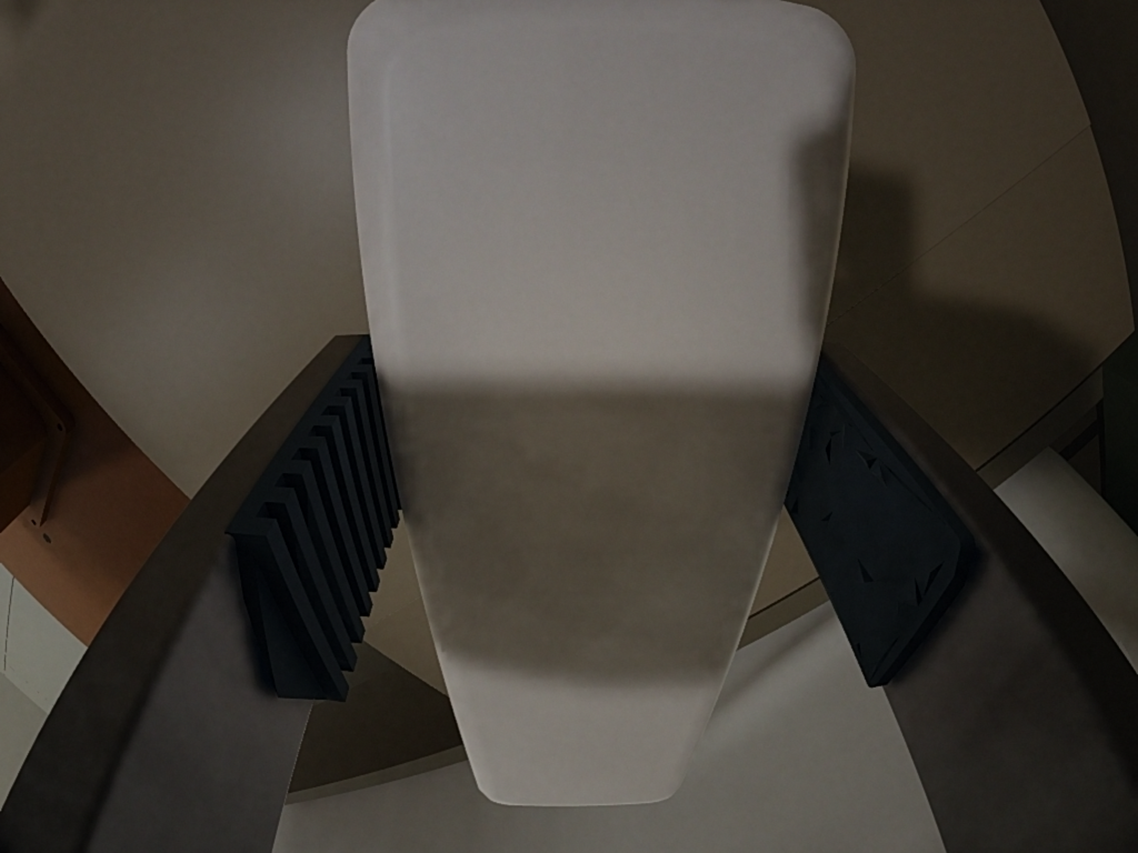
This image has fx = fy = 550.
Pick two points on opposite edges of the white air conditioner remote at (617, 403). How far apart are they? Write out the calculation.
True size ≈ 5.0 cm
Edges: (381, 403), (808, 403)
Size in pixels = 808 - 381 = 427 px
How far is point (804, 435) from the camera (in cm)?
7.1
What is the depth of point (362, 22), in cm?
4.1
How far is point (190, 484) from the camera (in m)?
0.192
